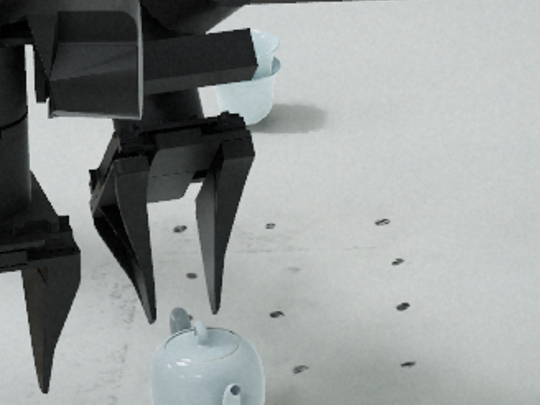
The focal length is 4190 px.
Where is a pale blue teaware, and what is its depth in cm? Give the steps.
Location: (224, 346)
Edge pixels: (169, 341), (240, 341)
Span in the image = 240 - 169 = 71 px
Real span: about 4.4 cm
Depth = focal length * real span / span in the image = 4190 * 4.4 / 71 = 259.7 cm
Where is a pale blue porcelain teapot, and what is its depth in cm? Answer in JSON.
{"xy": [211, 386], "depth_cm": 255.5}
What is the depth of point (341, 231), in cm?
290.2
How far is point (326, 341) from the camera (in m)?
2.748
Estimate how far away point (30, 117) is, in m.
3.107
